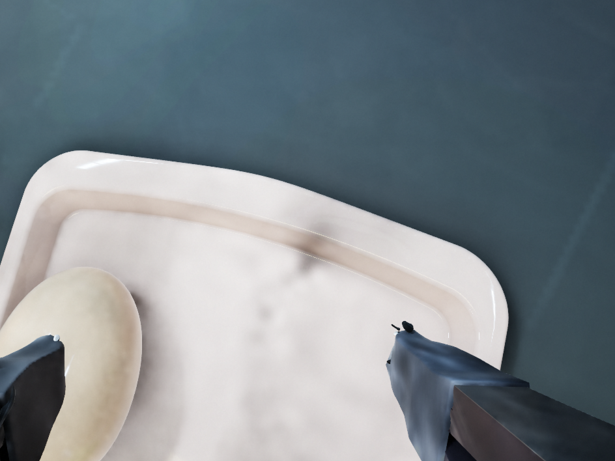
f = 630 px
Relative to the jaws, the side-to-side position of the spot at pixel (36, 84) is 7 cm left.
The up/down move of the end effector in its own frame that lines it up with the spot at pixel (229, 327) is 4 cm down.
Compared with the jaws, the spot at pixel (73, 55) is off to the left.
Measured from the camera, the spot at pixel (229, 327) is 19 cm away.
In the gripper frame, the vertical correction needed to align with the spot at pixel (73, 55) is 3 cm up.
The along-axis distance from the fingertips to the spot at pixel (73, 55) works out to 12 cm.
